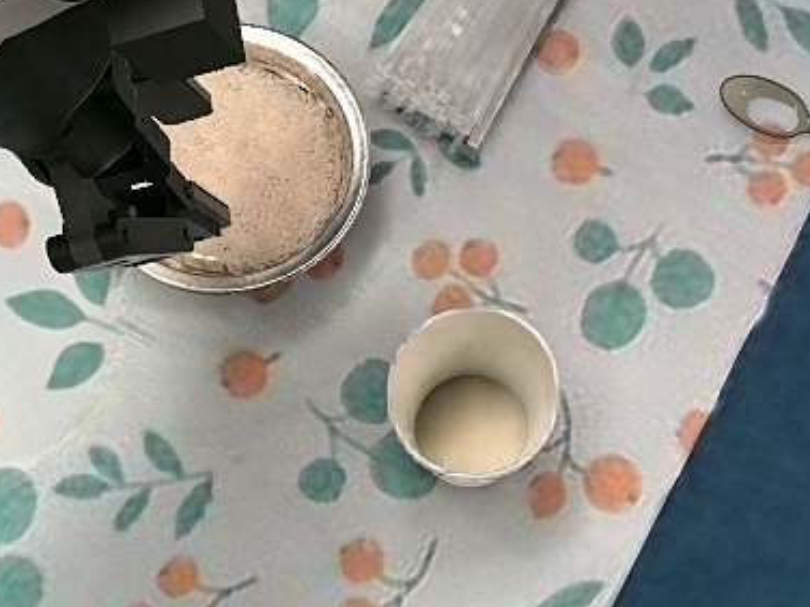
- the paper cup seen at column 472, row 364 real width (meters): 0.071
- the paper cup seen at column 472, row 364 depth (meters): 0.568
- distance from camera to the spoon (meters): 0.620
